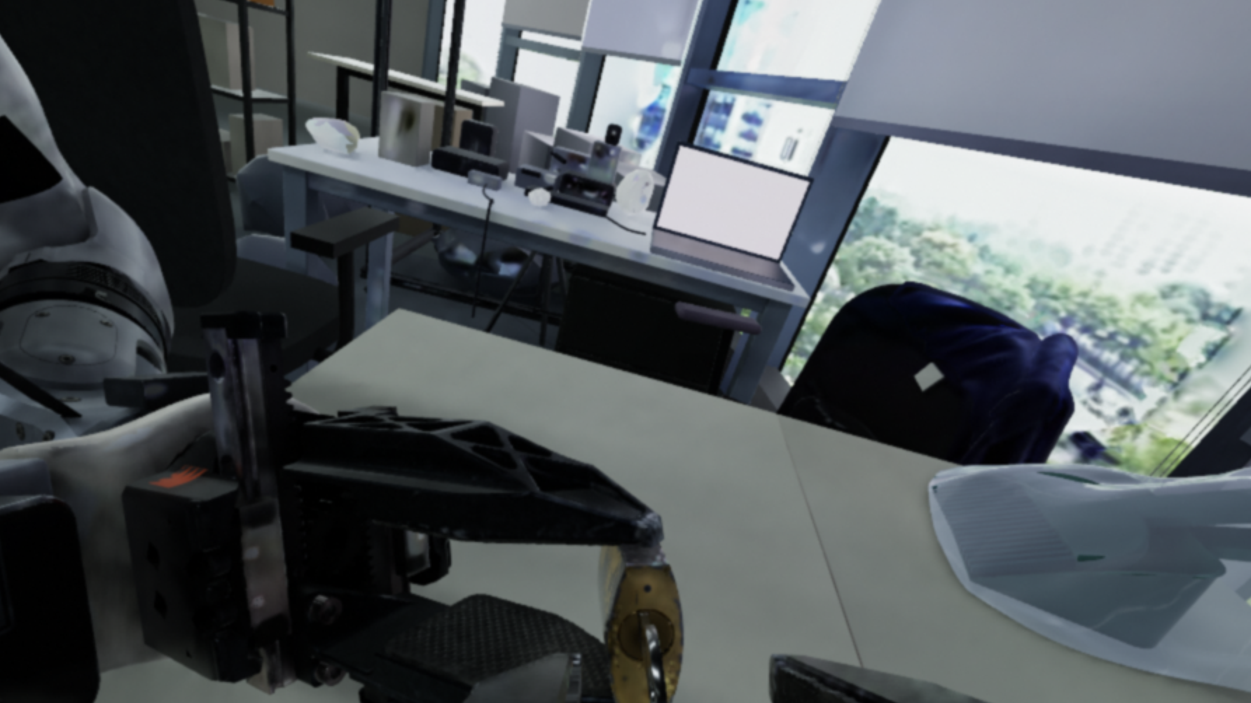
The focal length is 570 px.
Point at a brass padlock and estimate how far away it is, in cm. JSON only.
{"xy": [632, 594], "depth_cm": 8.1}
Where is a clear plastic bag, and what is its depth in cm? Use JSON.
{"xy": [1241, 517], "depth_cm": 36.9}
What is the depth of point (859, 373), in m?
1.207
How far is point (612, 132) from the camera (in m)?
1.528
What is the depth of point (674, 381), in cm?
147.9
